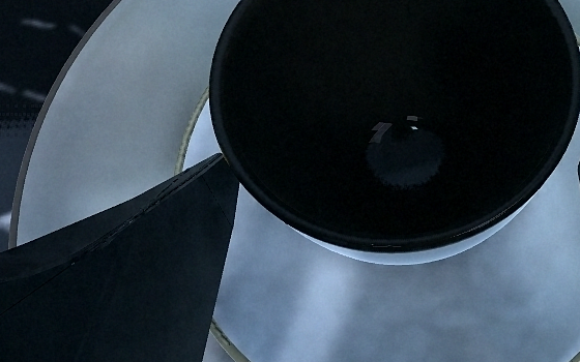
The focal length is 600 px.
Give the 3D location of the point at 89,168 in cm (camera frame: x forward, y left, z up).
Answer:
(20.5, 6.0, 0.5)

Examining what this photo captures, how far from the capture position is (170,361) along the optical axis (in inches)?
4.89

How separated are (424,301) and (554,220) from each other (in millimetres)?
47

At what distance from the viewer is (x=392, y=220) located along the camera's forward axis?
182 mm

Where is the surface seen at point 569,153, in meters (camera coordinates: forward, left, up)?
(0.178, -0.089, 0.008)

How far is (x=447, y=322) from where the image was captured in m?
0.173

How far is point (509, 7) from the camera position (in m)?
0.136

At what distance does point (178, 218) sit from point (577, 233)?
0.378 feet

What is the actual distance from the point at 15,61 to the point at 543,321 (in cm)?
25.4

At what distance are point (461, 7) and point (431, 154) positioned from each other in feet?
0.170

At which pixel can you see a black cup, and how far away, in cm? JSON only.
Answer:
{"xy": [396, 60], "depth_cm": 17.4}

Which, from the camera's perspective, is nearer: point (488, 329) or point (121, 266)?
point (121, 266)

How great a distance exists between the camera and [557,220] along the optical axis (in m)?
0.173

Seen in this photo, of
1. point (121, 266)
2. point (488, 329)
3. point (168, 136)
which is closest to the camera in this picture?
point (121, 266)

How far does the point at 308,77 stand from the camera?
167mm

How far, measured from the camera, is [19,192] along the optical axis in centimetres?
19.5

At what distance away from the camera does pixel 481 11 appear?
0.479 ft
